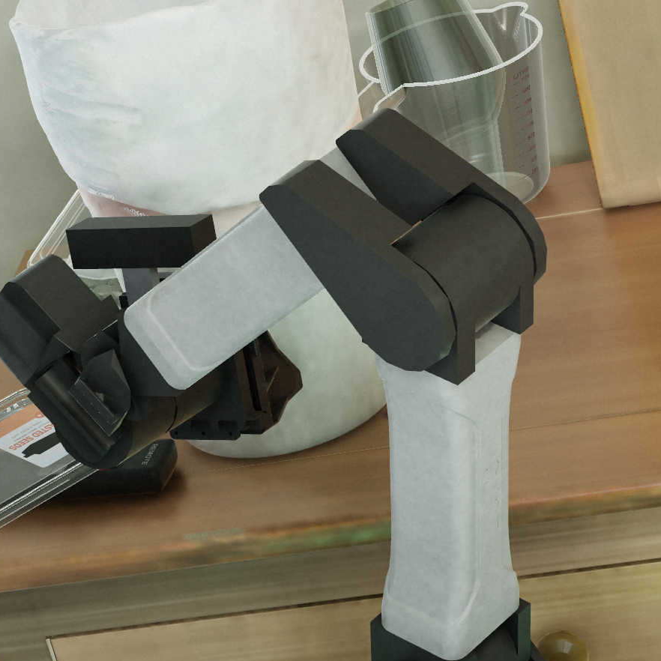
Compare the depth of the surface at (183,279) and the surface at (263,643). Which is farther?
surface at (263,643)

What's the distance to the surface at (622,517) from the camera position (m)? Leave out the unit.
2.08

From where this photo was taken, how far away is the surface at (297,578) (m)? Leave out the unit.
2.14

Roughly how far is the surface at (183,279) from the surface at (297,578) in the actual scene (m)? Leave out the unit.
0.42

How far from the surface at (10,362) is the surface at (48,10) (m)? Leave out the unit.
0.30

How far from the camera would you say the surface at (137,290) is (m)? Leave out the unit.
1.94

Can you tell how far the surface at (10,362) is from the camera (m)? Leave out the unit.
1.91

